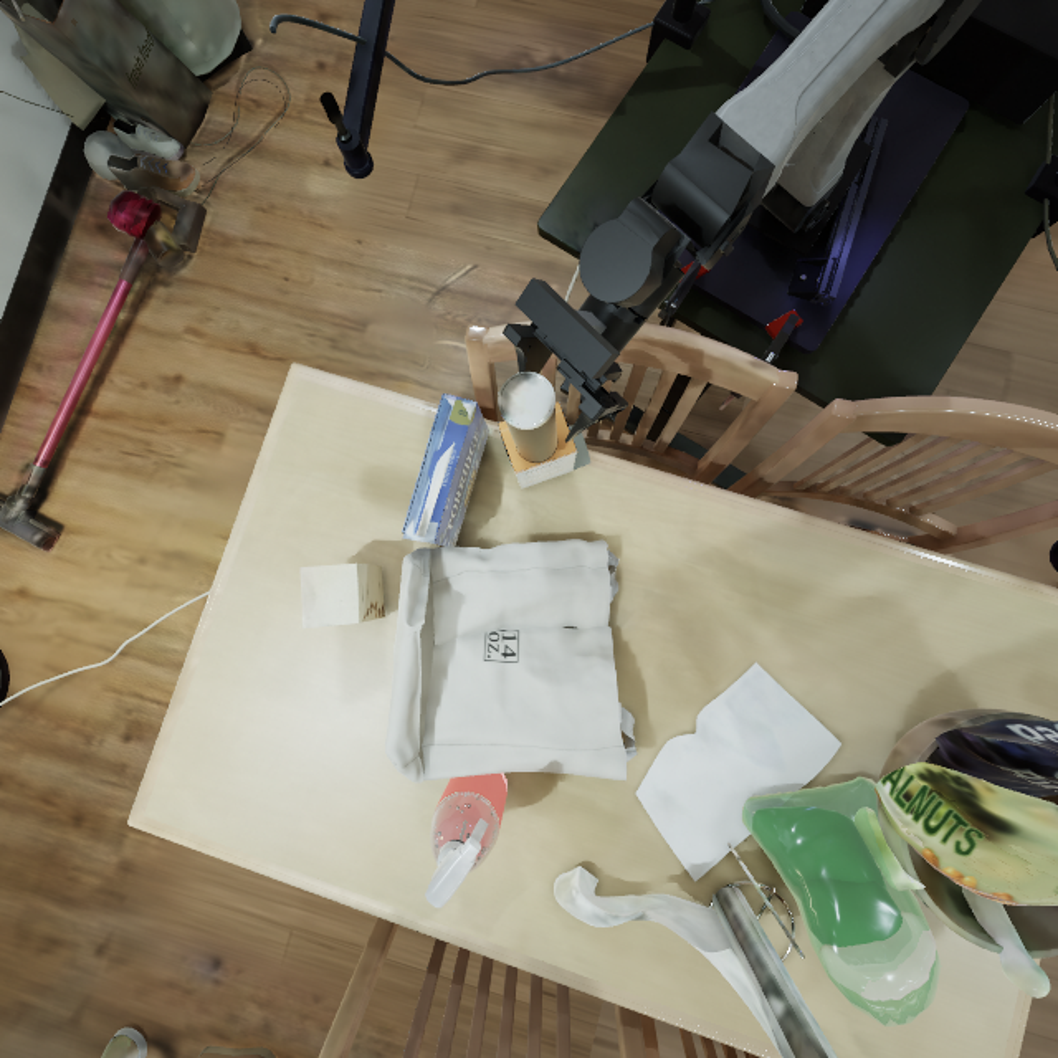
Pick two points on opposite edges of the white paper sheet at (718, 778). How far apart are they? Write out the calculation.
True span ~ 27.2 cm
Edges: (659, 831), (800, 706)
Span in the image = sqrt((800 - 659)**2 + (831 - 706)**2) = 188 px
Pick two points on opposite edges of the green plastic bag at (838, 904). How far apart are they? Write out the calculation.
True span ~ 13.7 cm
Edges: (803, 924), (903, 869)
Span in the image = sqrt((903 - 803)**2 + (924 - 869)**2) = 114 px
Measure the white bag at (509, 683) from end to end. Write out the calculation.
True span ~ 30.2 cm
Edges: (507, 544), (511, 771)
Span in the image = sqrt((511 - 507)**2 + (771 - 544)**2) = 227 px
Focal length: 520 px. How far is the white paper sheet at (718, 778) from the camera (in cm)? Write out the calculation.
Distance = focal length * true span / span in the image = 520 * 27.2 / 188 = 75.2 cm
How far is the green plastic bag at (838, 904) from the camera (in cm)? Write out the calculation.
Distance = focal length * true span / span in the image = 520 * 13.7 / 114 = 62.5 cm
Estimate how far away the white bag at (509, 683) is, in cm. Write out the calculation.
Distance = focal length * true span / span in the image = 520 * 30.2 / 227 = 69.2 cm
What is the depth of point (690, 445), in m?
1.47
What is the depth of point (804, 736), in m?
0.76
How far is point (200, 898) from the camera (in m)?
1.50
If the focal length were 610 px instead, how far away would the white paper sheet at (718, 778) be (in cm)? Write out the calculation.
Distance = focal length * true span / span in the image = 610 * 27.2 / 188 = 88.3 cm
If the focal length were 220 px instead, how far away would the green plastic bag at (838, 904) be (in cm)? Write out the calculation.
Distance = focal length * true span / span in the image = 220 * 13.7 / 114 = 26.4 cm
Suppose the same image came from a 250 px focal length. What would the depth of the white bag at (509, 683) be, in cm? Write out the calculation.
Distance = focal length * true span / span in the image = 250 * 30.2 / 227 = 33.3 cm
